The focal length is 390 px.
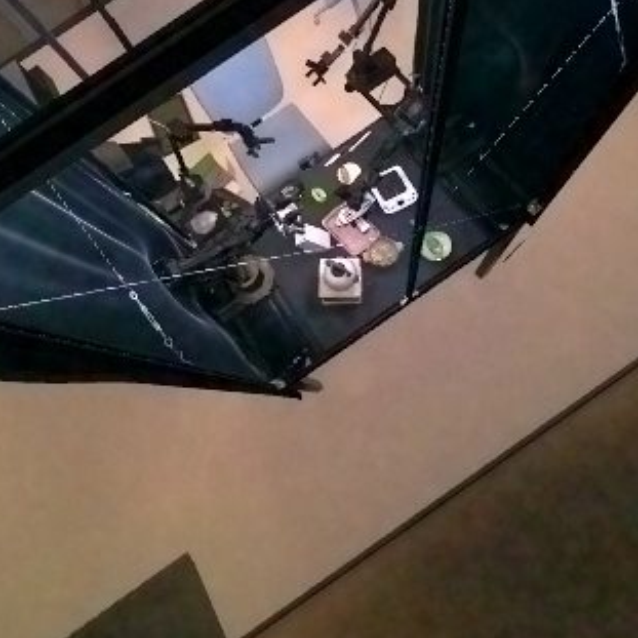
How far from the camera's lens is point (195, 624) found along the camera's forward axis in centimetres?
193.3

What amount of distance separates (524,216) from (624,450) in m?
0.832

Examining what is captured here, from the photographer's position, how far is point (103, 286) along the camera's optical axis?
745mm

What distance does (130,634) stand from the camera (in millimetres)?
1598

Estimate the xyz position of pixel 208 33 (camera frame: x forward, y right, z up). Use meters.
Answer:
(0.251, -0.078, 0.208)

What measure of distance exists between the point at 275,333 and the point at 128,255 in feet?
2.277

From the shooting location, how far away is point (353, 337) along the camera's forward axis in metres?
1.471

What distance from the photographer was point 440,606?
1151mm

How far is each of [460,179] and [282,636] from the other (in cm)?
200.7

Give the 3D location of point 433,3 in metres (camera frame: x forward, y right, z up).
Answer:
(1.204, 0.389, 1.102)

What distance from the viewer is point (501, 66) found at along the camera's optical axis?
1277 mm

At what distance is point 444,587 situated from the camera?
1.227 meters

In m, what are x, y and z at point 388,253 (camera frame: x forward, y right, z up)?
(1.499, 0.271, 0.300)

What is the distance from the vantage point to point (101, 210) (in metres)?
0.994

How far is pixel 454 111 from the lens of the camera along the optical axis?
1555 millimetres
